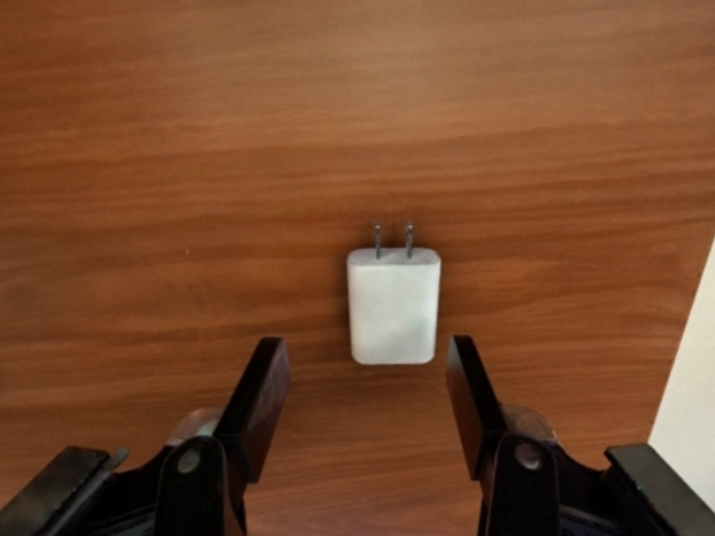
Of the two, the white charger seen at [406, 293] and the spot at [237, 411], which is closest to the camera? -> spot at [237, 411]
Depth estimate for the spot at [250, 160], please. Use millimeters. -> 135
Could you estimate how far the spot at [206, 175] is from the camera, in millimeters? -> 138
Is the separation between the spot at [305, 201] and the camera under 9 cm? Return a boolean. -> false
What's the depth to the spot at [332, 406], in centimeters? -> 18.1
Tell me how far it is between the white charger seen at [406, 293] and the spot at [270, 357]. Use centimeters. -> 5.7
